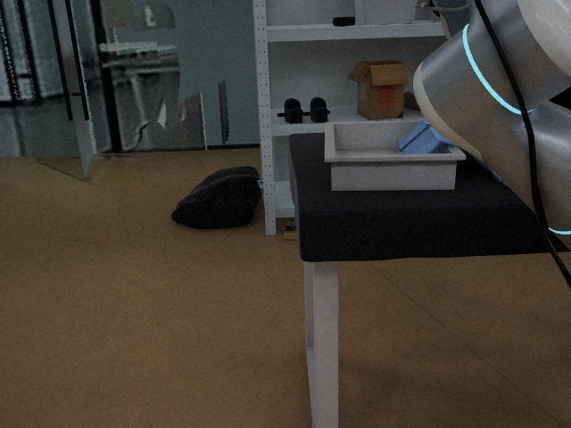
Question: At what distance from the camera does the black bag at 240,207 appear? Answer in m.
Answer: 2.97

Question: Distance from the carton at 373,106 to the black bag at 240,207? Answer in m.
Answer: 0.90

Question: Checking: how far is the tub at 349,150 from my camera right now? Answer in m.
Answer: 1.41

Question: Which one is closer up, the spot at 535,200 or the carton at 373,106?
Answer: spot at 535,200

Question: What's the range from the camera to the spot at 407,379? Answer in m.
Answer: 1.72

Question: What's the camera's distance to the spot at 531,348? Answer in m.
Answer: 1.85

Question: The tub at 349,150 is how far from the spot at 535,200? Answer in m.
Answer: 0.79

